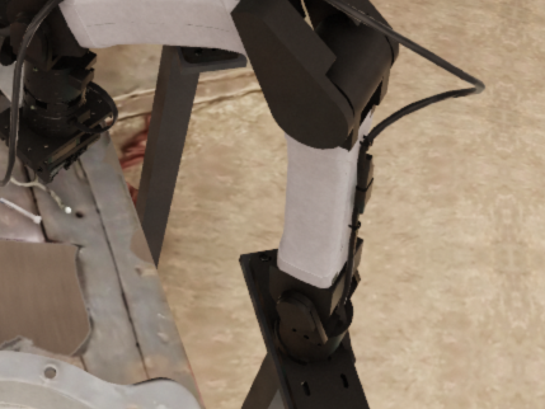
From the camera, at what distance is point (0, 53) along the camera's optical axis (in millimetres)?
932

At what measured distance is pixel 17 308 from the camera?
105.4 centimetres

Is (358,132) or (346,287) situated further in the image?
(346,287)

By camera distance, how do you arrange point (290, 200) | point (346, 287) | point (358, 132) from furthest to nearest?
point (346, 287) > point (290, 200) > point (358, 132)

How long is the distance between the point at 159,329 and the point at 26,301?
0.443ft

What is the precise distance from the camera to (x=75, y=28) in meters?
0.84

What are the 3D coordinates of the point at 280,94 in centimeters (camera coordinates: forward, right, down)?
(76.2, 0.5, -7.8)

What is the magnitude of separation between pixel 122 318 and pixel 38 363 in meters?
0.19

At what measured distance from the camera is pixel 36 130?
0.99 m

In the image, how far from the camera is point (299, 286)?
0.96m

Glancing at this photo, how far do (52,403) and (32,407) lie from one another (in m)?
0.02

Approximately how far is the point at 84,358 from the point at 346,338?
0.839 feet

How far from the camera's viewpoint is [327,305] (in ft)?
3.17

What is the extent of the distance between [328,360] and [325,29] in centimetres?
40.5

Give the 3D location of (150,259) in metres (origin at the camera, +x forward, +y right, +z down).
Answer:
(1.112, -0.126, 0.057)

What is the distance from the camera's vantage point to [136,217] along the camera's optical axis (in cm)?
113.5

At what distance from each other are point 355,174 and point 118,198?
1.201ft

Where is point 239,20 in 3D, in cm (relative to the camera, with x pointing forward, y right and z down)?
(72.6, -2.2, -12.4)

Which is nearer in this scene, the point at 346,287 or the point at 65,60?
the point at 65,60

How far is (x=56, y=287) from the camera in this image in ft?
3.52

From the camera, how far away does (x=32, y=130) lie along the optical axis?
99.7 centimetres

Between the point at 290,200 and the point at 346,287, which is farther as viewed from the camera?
the point at 346,287

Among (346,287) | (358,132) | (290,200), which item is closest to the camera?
(358,132)
